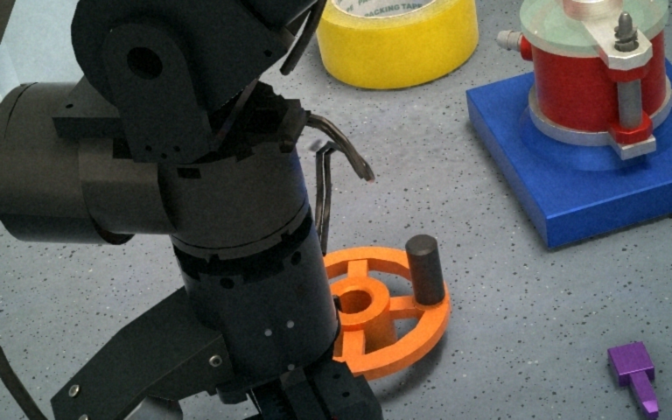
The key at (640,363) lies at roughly 70.2 cm from the camera.
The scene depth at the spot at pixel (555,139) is 81.7 cm.
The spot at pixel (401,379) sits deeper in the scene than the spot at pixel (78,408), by 13.3 cm.
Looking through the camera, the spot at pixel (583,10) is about 78.0 cm away.
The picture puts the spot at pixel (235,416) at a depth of 73.5 cm.
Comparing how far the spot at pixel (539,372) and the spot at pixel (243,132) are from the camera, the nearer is the spot at pixel (243,132).
